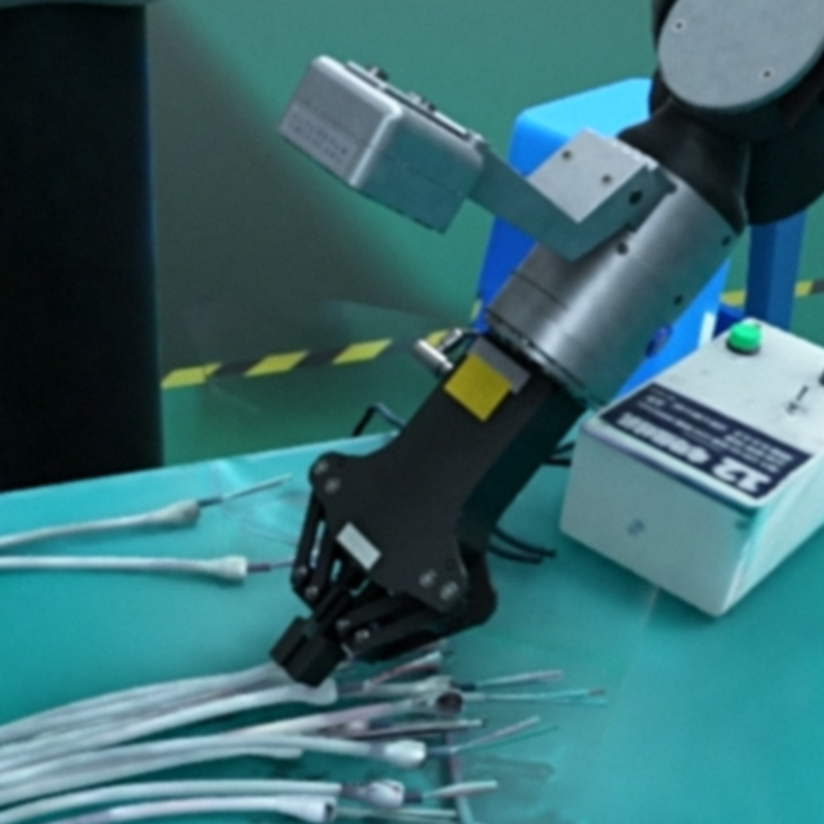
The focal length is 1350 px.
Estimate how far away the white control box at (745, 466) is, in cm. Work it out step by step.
Real span ≈ 10.6 cm
Edges: (661, 371), (808, 537)
Span in the image = √((808 - 661)² + (537 - 371)²) = 222 px
Depth = focal length × real span / span in the image = 1350 × 10.6 / 222 = 64.5 cm
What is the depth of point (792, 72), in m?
0.425
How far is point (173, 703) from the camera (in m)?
0.527
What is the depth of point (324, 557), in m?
0.504
